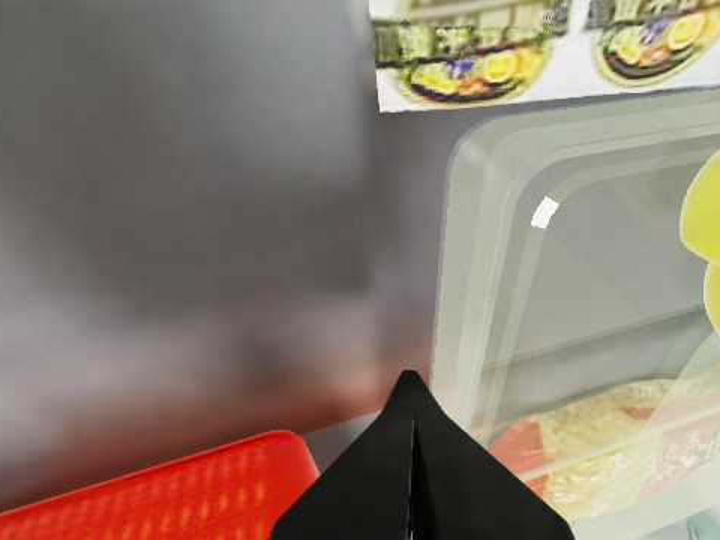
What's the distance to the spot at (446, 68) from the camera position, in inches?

About 4.6 in.

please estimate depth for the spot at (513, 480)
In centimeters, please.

About 7.1 cm.

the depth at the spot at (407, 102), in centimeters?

About 12.0 cm.

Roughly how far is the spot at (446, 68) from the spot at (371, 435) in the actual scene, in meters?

About 0.095 m.

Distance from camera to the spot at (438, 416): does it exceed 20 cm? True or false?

False.

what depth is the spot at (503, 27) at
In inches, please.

About 4.4 in.

